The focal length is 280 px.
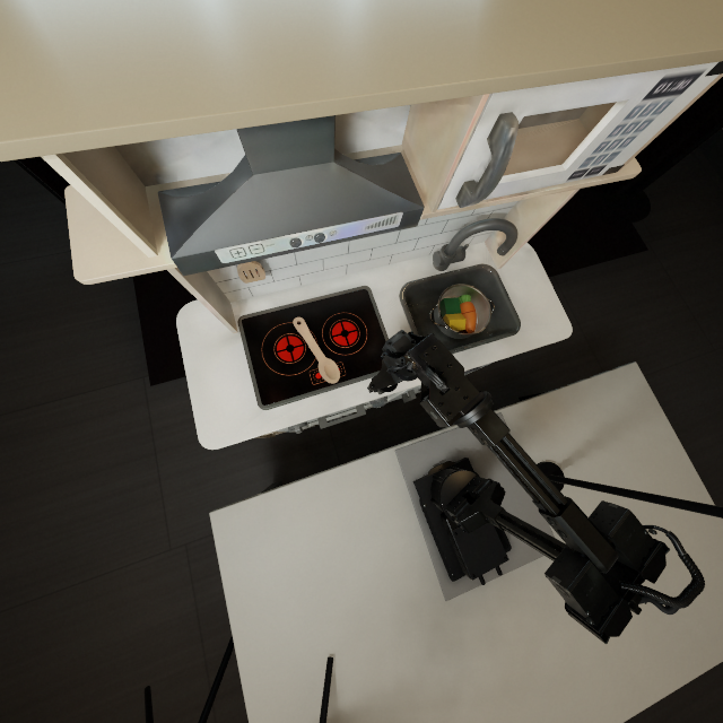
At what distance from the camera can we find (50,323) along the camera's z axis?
3.477 feet

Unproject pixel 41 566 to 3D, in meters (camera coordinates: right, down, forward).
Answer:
(-0.997, 0.638, 0.876)

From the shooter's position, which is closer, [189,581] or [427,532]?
[427,532]

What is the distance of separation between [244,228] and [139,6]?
14.7cm

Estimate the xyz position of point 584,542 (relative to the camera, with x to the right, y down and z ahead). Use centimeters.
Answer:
(20.3, 16.5, 25.6)

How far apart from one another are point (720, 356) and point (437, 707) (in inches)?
72.39

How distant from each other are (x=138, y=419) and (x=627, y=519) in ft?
4.217

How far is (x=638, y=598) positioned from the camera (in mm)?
259

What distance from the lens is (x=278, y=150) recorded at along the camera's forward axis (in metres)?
0.246

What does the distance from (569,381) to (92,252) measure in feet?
4.912

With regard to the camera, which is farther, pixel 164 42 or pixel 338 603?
pixel 338 603

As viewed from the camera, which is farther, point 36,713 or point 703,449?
point 703,449

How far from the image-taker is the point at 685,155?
1236mm

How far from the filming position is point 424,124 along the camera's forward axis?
0.308m

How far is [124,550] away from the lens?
0.907 m

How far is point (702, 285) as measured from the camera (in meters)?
1.403

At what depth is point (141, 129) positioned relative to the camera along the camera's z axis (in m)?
0.173
